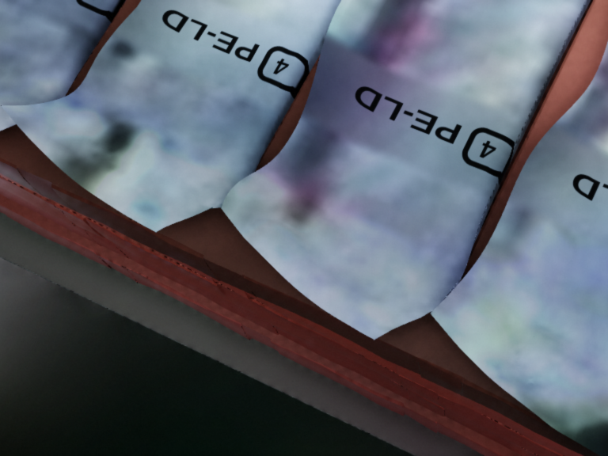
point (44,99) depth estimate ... 33.3 cm.
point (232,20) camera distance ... 33.7 cm.
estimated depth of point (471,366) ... 28.5 cm.
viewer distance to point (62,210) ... 38.3 cm.
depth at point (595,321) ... 28.1 cm.
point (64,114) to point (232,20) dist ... 6.8 cm.
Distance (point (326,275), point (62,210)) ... 14.1 cm.
